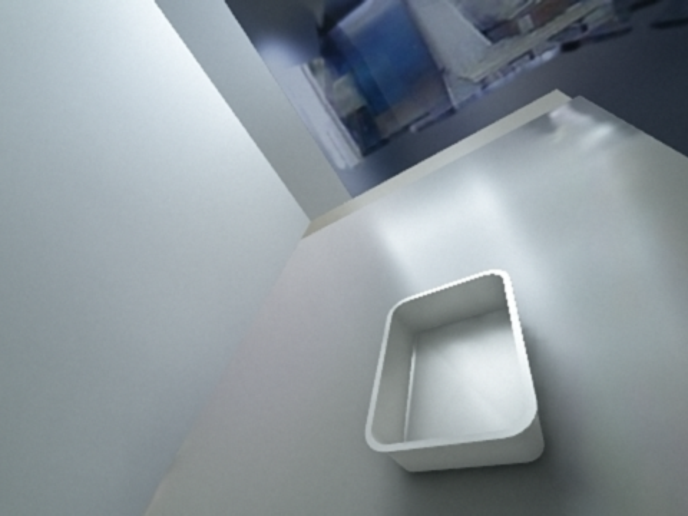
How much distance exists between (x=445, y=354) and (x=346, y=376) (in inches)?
5.09

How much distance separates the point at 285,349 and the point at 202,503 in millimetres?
237

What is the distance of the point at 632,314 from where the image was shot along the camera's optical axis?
334 mm

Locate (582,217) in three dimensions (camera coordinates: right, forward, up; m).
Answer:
(0.279, 0.472, 0.048)

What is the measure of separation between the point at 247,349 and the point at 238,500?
312 millimetres

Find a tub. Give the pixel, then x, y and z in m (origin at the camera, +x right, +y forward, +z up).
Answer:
(475, 366), at (0.124, 0.375, -0.103)

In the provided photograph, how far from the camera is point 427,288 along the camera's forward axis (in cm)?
52.9

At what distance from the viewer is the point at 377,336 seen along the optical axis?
505mm

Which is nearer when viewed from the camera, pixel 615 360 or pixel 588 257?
pixel 615 360

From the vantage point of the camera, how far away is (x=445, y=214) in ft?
2.247

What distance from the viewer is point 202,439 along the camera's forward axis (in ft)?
1.757

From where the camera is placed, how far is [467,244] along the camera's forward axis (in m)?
0.563

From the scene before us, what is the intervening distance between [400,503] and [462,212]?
46.3 centimetres

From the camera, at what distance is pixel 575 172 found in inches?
22.00

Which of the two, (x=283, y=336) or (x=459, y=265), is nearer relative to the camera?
(x=459, y=265)

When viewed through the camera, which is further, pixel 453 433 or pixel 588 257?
pixel 588 257

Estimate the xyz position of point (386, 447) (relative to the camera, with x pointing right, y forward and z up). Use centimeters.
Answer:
(3.2, 30.0, -14.7)

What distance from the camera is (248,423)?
0.505 metres
